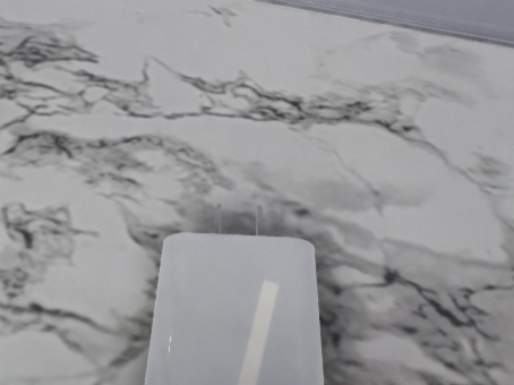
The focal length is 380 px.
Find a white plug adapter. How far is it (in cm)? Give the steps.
Position in the image: (203, 357)
Endpoints: (155, 303), (319, 311)
Size in the image = √((319 - 155)² + (311 - 303)²) = 164 px
Physical size ≈ 4.1 cm
Depth = focal length × physical size / size in the image = 380 × 4.1 / 164 = 9.5 cm
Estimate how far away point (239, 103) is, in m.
0.163
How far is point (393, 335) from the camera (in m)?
0.118
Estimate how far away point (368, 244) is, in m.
0.132
